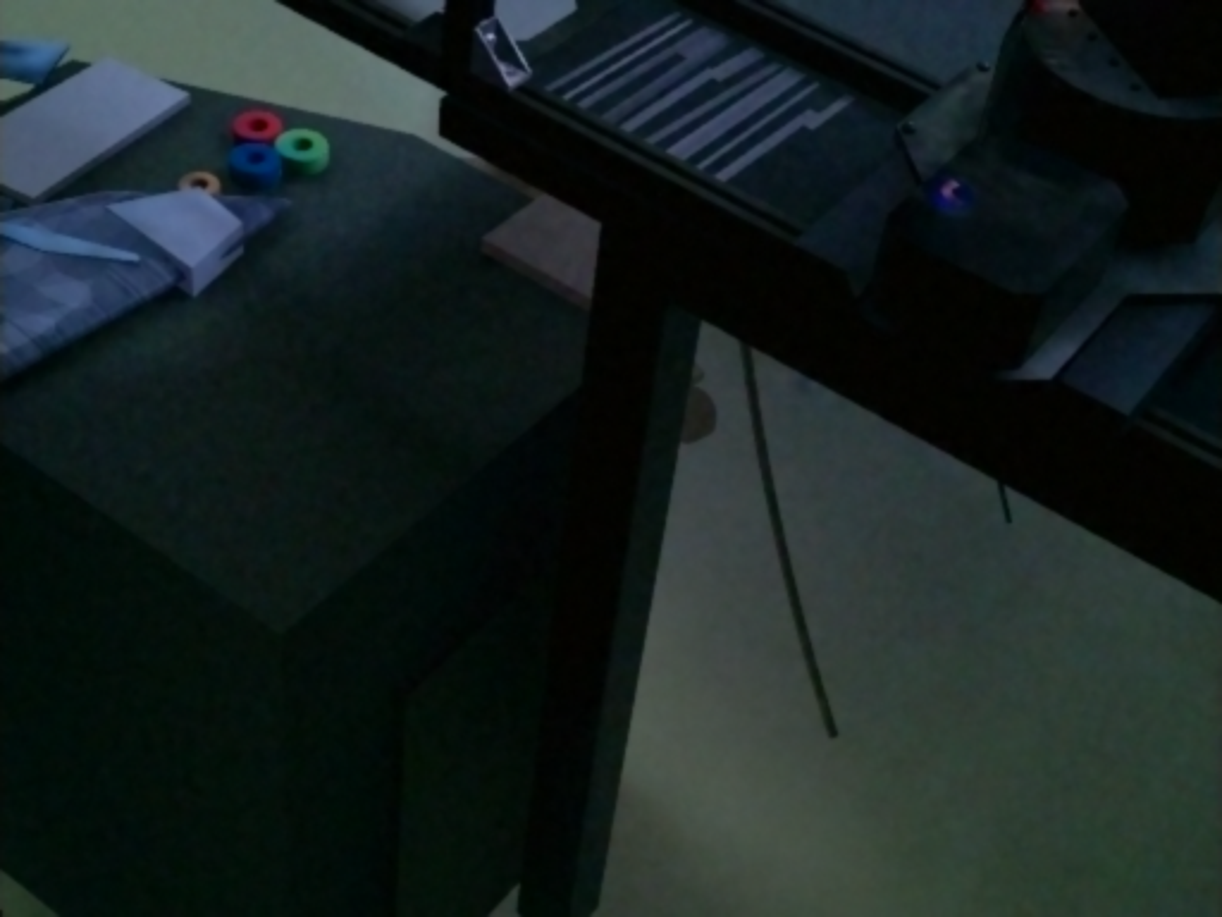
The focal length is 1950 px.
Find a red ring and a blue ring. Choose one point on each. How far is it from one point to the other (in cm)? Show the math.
Red ring: pixel (261, 125), depth: about 139.3 cm
Blue ring: pixel (251, 170), depth: about 134.3 cm
Gap in the image plane: about 4.0 cm
Depth gap = 139.3 - 134.3 = 5.0 cm
Straight-line distance = sqrt(gap in the image plane^2 + depth gap^2) = sqrt(4.0^2 + 5.0^2) = 6.4 cm
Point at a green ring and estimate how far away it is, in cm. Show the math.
Position in the image: (294, 151)
Opposite edges: (279, 152), (328, 152)
Size in the image = 328 - 279 = 49 px
Physical size: about 3.4 cm
Depth = focal length * physical size / size in the image = 1950 * 3.4 / 49 = 135.3 cm
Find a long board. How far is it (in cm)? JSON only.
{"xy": [56, 134], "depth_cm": 136.4}
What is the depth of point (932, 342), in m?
0.90
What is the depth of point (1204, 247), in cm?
98.0
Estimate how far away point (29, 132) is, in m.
1.36
